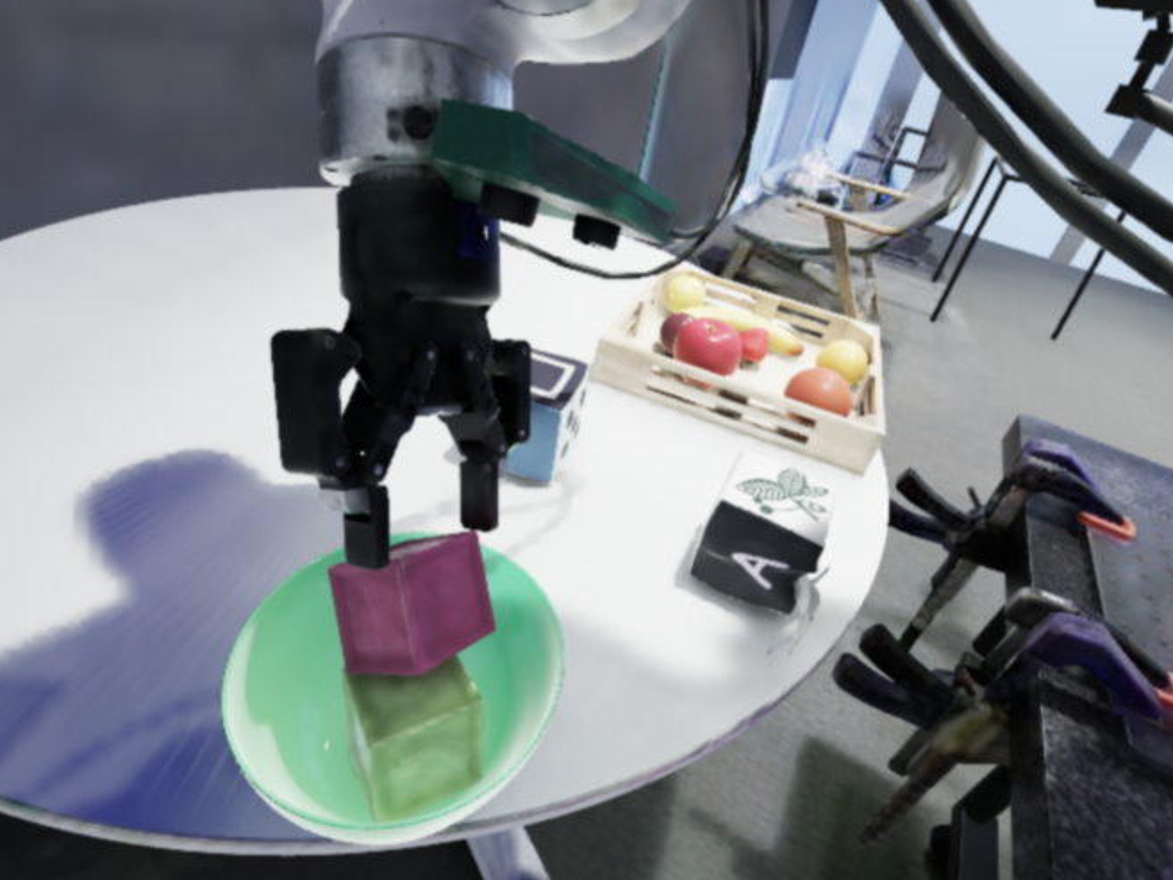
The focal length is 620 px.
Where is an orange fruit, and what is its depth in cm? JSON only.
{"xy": [816, 386], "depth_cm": 63.2}
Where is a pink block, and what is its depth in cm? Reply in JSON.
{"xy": [372, 614], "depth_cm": 29.9}
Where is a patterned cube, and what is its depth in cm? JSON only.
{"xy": [770, 554], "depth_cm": 43.2}
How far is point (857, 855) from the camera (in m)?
1.04
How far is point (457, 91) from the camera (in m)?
0.26
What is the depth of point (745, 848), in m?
1.01
